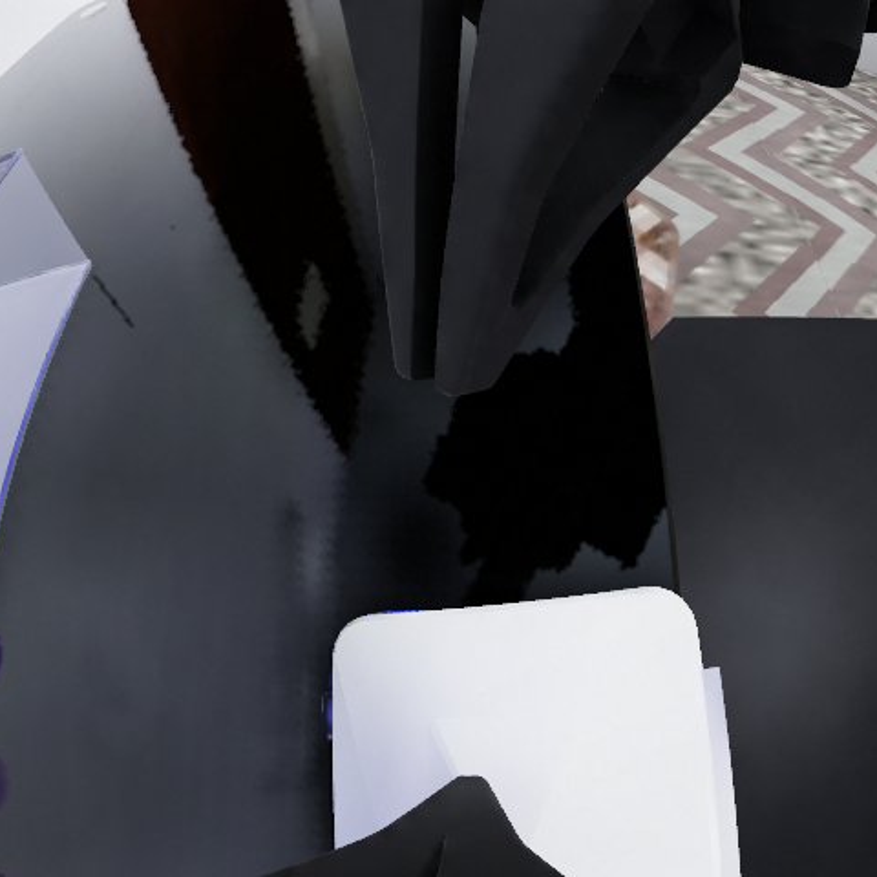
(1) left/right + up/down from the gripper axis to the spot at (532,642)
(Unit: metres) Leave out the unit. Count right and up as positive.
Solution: [0.010, 0.024]
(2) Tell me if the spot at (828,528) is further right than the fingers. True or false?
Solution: True
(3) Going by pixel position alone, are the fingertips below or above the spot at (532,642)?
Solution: Below
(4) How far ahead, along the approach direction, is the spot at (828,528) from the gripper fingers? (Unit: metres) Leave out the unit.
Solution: 0.289
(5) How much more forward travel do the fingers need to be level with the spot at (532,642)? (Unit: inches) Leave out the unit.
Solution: 0.6
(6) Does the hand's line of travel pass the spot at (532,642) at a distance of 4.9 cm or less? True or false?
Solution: True
